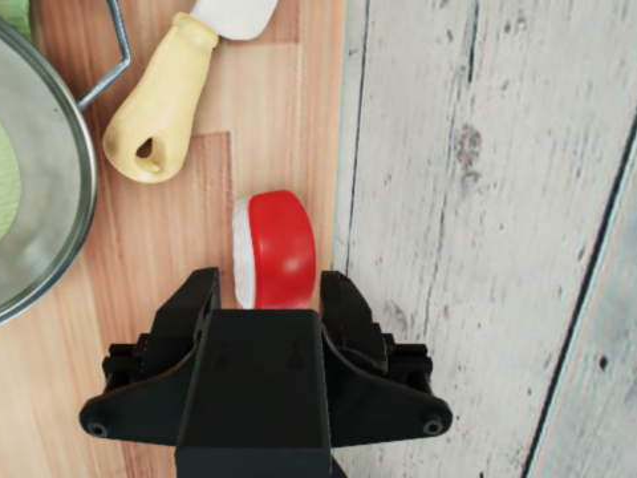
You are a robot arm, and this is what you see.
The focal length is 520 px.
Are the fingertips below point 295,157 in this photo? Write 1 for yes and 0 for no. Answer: 1.
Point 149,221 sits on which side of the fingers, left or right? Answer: That's left.
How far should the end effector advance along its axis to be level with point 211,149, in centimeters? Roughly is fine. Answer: 2 cm or so.
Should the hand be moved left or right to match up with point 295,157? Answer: That's right.
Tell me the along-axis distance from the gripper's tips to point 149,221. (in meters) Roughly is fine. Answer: Looks like 0.01 m.
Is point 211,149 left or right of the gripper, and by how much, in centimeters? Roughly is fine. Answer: 2 cm left, approximately.
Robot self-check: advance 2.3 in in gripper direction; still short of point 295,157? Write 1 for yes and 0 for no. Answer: 0
